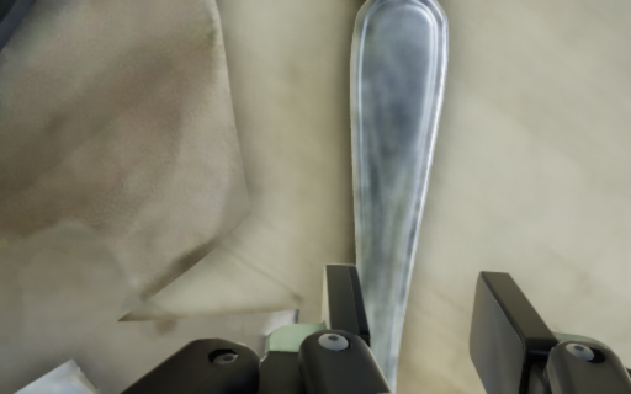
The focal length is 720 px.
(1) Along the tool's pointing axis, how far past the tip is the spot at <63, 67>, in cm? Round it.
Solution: 2 centimetres from the fingertips.
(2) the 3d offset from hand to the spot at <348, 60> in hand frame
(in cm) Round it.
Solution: 1 centimetre left, 5 centimetres up and 3 centimetres forward in the hand's frame.
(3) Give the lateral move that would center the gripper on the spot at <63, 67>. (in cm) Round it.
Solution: About 8 centimetres left, I think.
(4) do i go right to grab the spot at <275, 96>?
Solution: no
